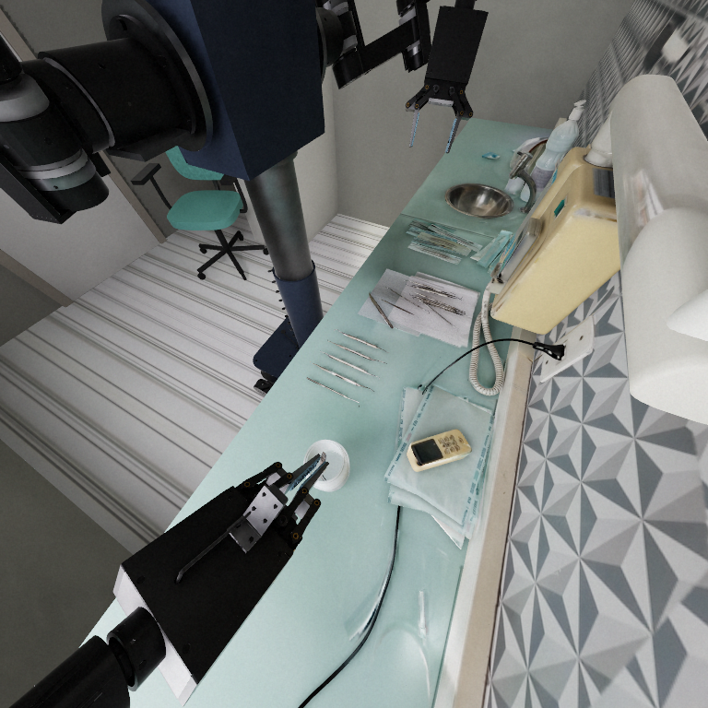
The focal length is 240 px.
What is the depth value of the yellow remote control seen at column 439, row 451?
17.9 in

What distance separates the grey handset seen at column 510, row 261 from the camera?
20.3 in

How much more distant than pixel column 448, row 482 is the steel sink seen at column 461, row 200?
28.0 in

Work out how far the black power cord seen at column 397, row 519 is from the camera's viewpoint.
17.4 in

Can you tell me which is farther away, pixel column 74, row 64 or the white paper towels seen at column 444, row 332?
The white paper towels seen at column 444, row 332

